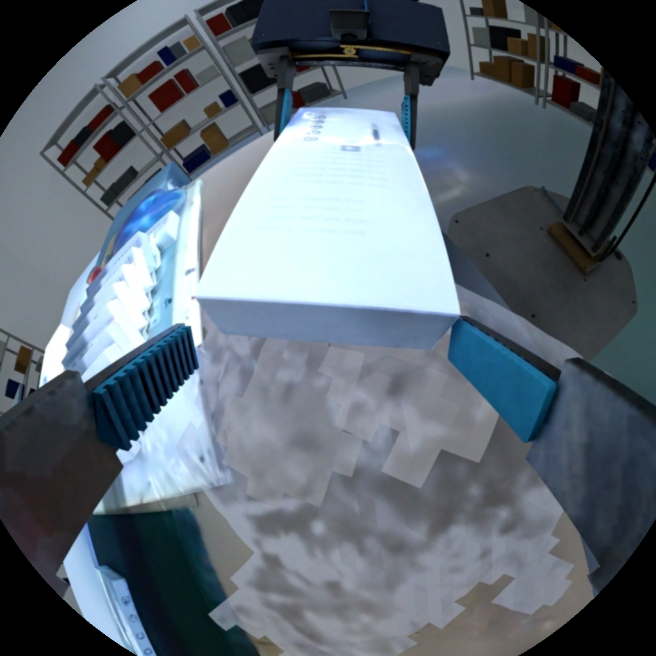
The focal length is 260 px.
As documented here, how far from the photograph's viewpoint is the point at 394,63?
5.30 inches

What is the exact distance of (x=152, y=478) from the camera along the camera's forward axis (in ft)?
0.825

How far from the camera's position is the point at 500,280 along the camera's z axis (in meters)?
0.530

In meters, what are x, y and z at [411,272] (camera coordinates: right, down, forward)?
(0.028, -0.019, 0.083)

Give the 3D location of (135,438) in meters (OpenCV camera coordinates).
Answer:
(-0.047, 0.027, 0.047)

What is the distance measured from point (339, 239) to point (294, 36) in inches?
7.82

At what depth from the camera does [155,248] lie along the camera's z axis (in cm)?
43.3

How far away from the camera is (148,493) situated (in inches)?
9.64

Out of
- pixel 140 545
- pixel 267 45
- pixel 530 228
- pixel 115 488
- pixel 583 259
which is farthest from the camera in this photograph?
pixel 530 228

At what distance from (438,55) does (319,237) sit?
20.7cm

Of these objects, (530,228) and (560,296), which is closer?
(560,296)

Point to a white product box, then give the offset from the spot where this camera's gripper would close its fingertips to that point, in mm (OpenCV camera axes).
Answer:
[359,275], offset (12, -22, -5)

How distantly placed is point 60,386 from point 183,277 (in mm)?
386

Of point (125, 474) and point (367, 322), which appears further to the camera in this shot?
point (125, 474)

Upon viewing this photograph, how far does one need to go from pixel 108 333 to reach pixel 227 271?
33.2cm

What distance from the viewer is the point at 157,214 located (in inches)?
18.58

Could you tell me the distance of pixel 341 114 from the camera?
0.168 metres

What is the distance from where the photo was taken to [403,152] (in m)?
0.129
